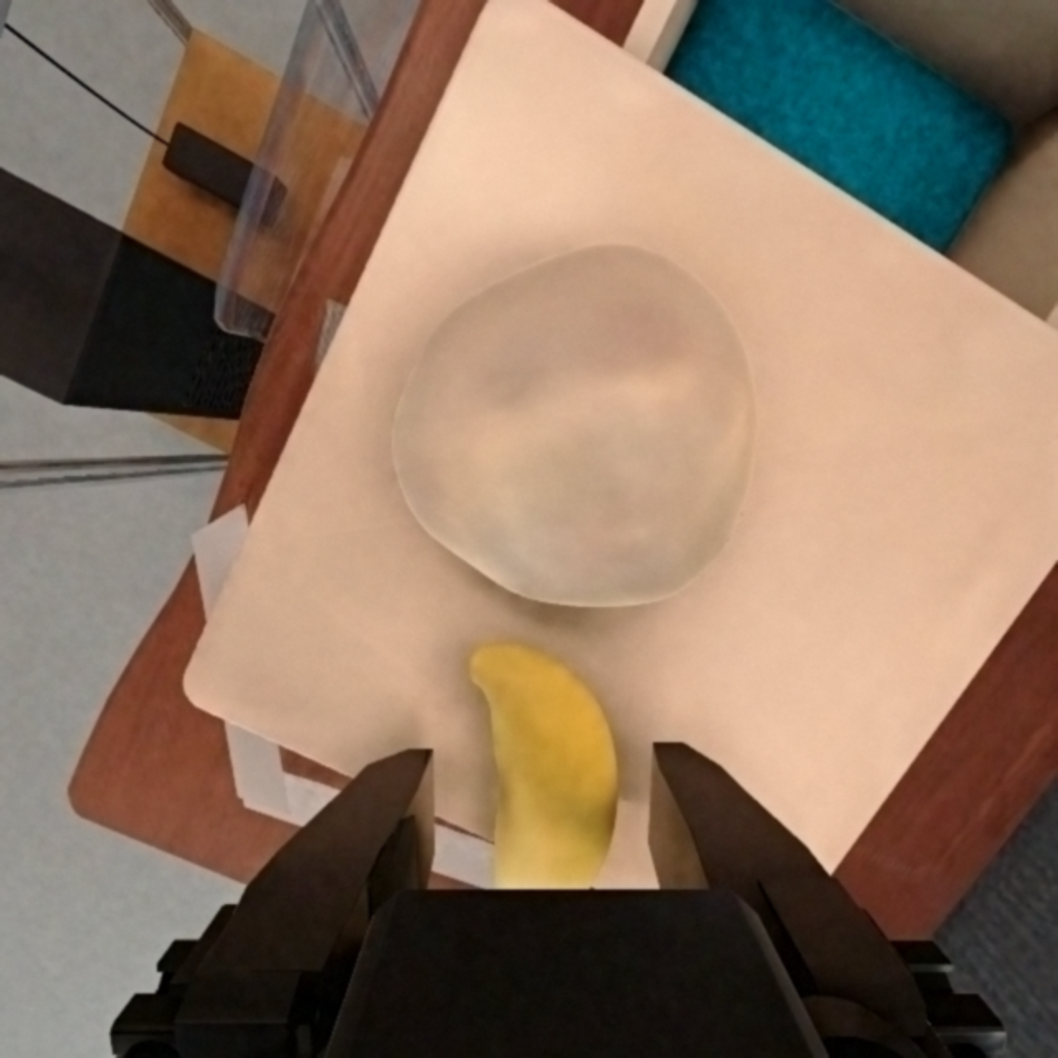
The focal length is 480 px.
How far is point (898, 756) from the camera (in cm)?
10.8
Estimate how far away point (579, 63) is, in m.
0.084
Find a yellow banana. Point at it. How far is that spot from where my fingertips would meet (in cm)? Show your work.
Where the fingertips would meet: at (541, 787), depth ≈ 10.2 cm
Yellow banana: at (552, 756), depth ≈ 8.2 cm
Forward = object depth - fingertip depth = 8.2 - 10.2 = -2.0 cm
Right of the fingertips ≈ 0.1 cm
Down from the fingertips ≈ -1.6 cm
Straight-line distance = √(forward² + right² + down²) = √((-2.0)² + 0.1² + (-1.6)²) = 2.6 cm
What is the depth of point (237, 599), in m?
0.099
